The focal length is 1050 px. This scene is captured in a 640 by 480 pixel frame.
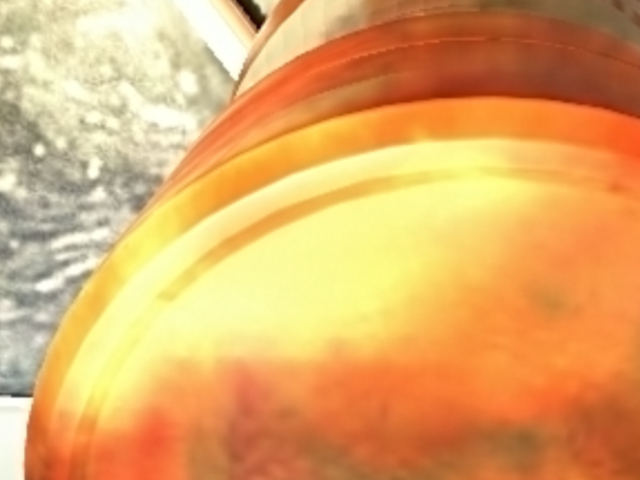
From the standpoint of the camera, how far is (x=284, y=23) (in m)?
0.136

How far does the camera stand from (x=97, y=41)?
247 mm

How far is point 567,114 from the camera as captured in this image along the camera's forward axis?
0.067 m

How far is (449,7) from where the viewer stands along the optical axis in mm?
116

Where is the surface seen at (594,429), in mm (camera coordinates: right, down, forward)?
(20, 14, 75)

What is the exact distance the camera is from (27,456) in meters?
0.083

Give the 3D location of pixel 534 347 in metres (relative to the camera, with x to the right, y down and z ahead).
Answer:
(0.015, 0.008, 0.073)

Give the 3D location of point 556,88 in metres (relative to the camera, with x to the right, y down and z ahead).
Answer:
(0.016, -0.010, 0.070)

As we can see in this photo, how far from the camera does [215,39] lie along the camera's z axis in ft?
0.758

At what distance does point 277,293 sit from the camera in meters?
0.074

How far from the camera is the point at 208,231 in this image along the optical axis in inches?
2.81

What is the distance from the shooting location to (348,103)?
0.071 meters
